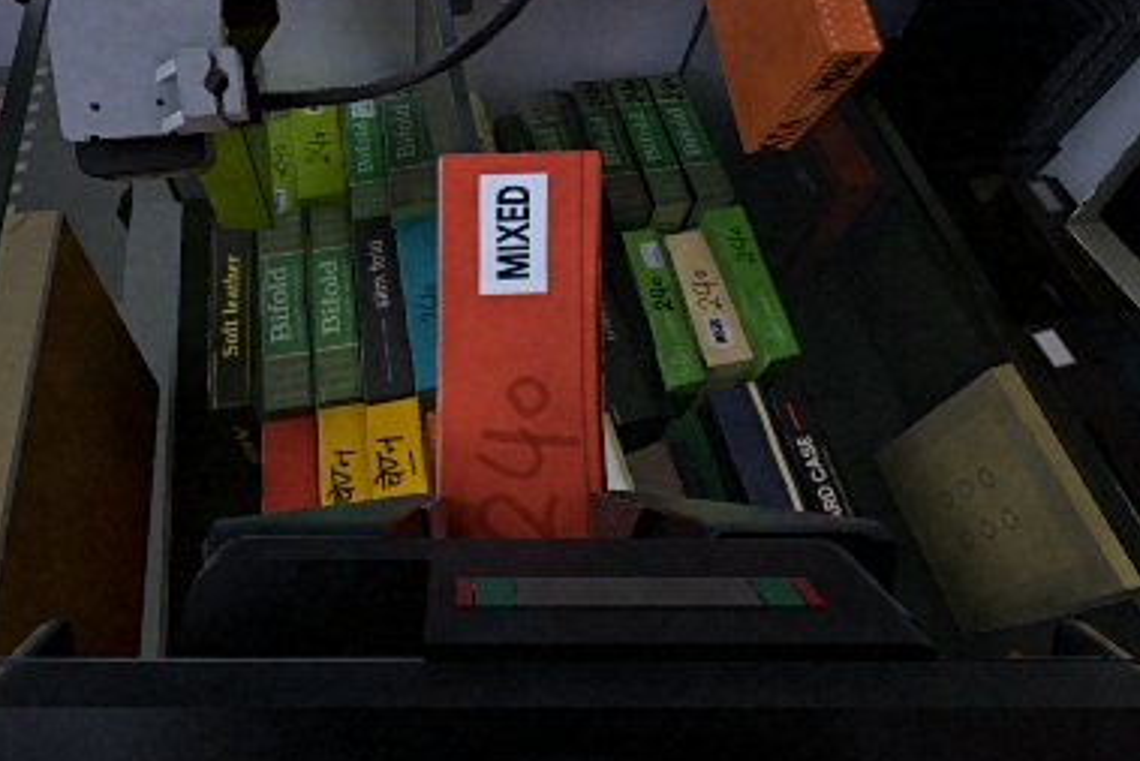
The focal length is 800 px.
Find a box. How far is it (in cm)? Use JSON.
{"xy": [521, 269], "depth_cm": 15.0}
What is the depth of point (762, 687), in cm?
6.4
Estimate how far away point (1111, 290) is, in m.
0.496
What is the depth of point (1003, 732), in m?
0.061
